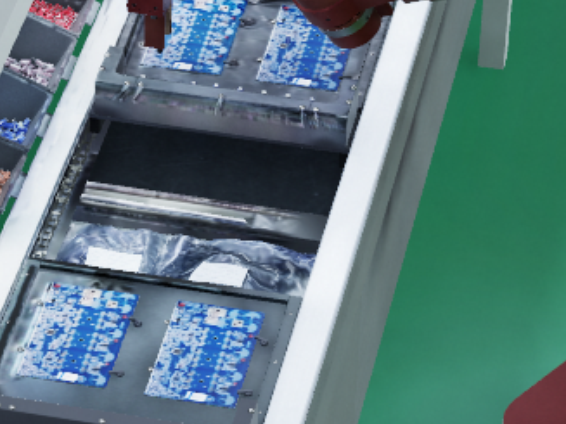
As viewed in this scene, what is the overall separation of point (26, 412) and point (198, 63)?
723 mm

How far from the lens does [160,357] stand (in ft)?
13.282

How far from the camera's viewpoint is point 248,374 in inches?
158.81

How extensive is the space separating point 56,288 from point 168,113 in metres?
0.331

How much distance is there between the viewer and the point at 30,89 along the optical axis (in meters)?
4.390

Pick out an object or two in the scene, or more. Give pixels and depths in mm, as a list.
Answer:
- dark grey tray [97,414]: 3897 mm

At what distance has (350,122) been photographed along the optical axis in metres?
4.377

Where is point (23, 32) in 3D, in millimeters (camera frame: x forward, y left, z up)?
(4491, 301, 209)

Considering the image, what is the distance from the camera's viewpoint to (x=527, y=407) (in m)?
4.900

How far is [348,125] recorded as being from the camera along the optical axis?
171.79 inches

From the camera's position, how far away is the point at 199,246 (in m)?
4.347

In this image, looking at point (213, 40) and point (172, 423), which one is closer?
point (172, 423)

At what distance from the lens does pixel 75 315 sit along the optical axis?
410.0 cm

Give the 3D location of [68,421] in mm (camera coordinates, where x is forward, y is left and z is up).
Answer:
(3891, 215, -210)

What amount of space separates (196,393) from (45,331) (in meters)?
0.187

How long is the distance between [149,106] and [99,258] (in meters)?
0.194
